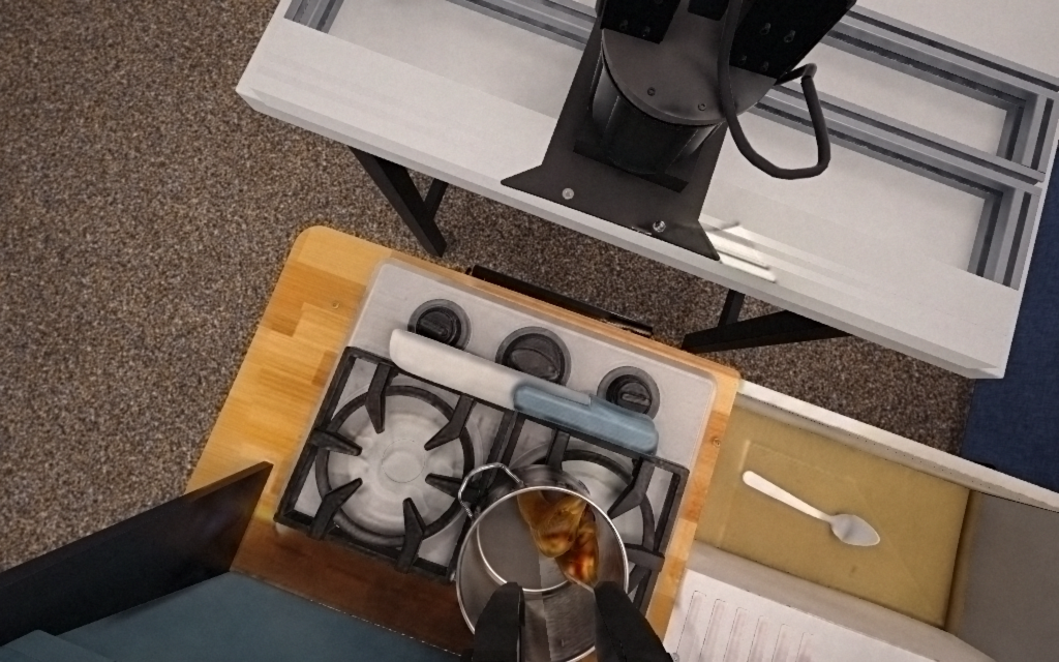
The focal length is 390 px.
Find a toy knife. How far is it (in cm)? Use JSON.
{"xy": [409, 351], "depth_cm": 28.2}
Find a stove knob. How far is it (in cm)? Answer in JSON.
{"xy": [526, 348], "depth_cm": 28.7}
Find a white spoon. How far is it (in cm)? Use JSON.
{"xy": [861, 536], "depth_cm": 38.9}
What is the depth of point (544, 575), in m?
0.271
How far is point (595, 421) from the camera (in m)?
0.281
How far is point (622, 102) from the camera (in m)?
0.228
